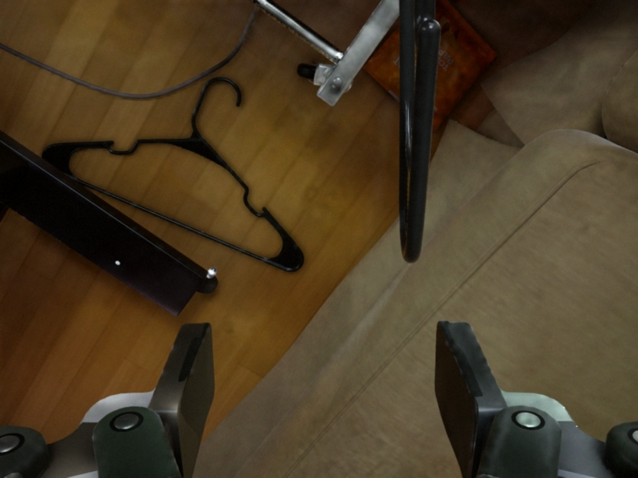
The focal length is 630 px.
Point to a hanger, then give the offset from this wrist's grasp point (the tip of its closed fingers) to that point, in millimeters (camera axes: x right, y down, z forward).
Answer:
(56, 153), offset (-383, -152, 747)

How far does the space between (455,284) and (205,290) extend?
51.3 cm

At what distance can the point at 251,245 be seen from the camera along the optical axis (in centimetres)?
95.1

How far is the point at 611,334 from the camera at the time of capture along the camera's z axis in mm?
481

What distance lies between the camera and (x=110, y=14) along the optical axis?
33.48 inches

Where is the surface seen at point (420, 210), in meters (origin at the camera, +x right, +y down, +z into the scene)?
(0.034, -0.010, 0.211)

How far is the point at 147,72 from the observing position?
2.866 ft

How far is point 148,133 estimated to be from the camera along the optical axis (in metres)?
0.901

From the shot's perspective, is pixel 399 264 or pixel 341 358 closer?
pixel 341 358

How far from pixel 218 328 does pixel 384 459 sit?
514 mm

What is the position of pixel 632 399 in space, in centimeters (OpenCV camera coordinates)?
(25.3, 13.0, 50.6)

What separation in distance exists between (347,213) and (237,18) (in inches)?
12.30

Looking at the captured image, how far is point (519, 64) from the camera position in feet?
2.667

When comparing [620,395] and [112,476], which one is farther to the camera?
[620,395]

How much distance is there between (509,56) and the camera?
2.801ft

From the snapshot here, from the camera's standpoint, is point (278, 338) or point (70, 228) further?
point (278, 338)

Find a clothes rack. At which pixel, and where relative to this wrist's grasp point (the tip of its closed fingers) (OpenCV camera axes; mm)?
[359, 48], offset (45, -251, 572)

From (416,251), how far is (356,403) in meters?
0.333

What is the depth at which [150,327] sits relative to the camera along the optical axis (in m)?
1.000
